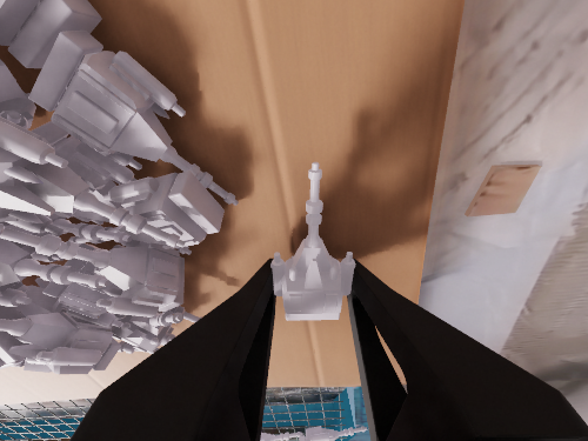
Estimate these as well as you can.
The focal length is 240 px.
How far is point x=212, y=208 from me, looking through this camera (mm)? Reply in plain English. Answer: The camera is 97 millimeters from point x=212, y=208.
how about point x=21, y=347, is it farther than 200 millimeters from the camera
Write 1 for yes and 0 for no. Answer: 0
What's the camera depth reading for point x=91, y=233 (mm)? Reply in plain English. Answer: Around 95 millimeters.
In three-dimensional space, how far apart are point x=245, y=9 and point x=91, y=233 (mm)? Reply in plain English. Answer: Close to 95 millimeters.
